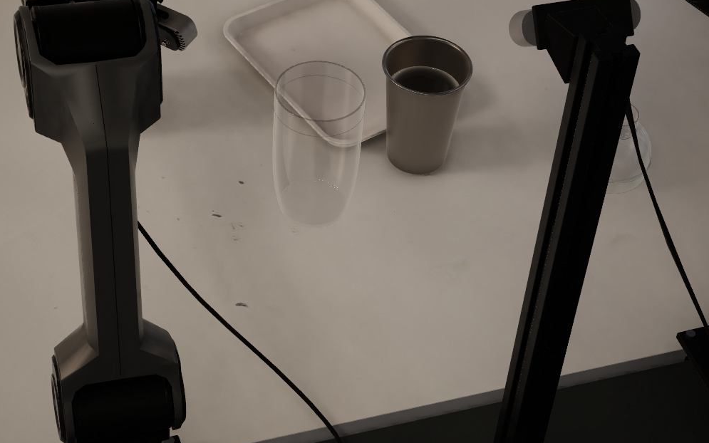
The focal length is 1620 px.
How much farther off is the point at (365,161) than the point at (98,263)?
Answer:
1.7 feet
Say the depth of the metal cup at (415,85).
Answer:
5.4 feet
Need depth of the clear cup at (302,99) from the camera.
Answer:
5.2 feet
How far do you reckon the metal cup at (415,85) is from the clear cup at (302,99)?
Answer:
0.4 feet
